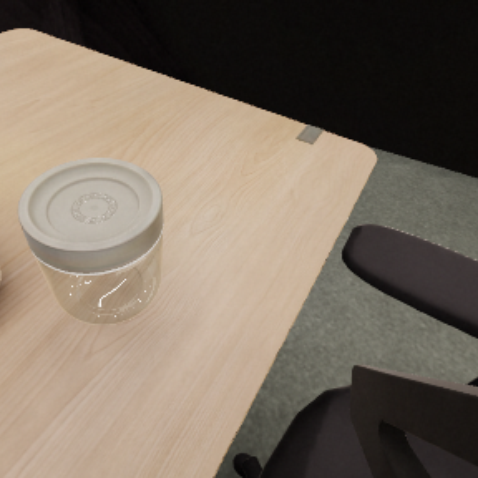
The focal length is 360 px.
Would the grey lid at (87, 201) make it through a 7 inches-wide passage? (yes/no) Yes.
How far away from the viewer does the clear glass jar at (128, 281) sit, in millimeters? Somewhere near 209 millimeters.
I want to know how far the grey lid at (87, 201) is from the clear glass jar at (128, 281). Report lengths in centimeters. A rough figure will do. Looks like 5 centimeters.
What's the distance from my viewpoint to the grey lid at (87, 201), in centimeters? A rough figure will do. I'd say 21 centimeters.
